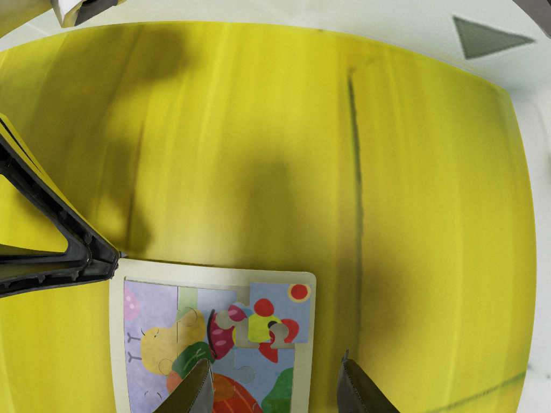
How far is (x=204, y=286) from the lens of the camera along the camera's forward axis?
5.30 inches

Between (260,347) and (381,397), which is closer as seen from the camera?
(381,397)

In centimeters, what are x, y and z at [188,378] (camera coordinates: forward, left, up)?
(7.4, 2.7, -5.3)

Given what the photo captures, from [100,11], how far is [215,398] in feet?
0.613

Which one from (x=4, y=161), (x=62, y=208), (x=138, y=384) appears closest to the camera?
(x=4, y=161)

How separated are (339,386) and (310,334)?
0.048 m

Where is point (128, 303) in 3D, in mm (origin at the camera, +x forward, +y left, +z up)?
(127, 75, -50)

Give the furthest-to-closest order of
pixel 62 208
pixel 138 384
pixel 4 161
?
pixel 138 384, pixel 62 208, pixel 4 161

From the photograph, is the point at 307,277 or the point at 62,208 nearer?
the point at 62,208

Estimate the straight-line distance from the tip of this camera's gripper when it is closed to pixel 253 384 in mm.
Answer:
48

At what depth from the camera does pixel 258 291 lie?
13.2 centimetres

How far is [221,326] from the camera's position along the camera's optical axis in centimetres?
13.2

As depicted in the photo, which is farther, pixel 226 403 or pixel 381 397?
pixel 226 403

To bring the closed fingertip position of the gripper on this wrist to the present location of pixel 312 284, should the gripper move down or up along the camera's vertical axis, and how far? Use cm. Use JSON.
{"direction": "up", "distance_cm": 2.0}

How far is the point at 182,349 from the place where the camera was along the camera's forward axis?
0.125 m

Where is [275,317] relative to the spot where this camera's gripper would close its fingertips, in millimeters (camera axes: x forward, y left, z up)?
(40, 0, 6)

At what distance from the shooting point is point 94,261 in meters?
0.093

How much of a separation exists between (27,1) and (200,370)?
5.28 inches

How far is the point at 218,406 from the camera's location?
12.1cm

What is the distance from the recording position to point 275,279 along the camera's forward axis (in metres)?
0.136

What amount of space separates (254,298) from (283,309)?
0.050ft

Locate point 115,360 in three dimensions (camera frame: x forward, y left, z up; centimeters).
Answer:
(12.0, 8.6, -8.2)

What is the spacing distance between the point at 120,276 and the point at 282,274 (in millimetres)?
84

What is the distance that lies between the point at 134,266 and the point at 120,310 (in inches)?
0.99

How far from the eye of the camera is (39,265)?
7.6 cm

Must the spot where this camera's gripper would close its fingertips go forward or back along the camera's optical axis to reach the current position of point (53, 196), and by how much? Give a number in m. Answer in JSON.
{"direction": "back", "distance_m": 0.018}

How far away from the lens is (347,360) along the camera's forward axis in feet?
0.282
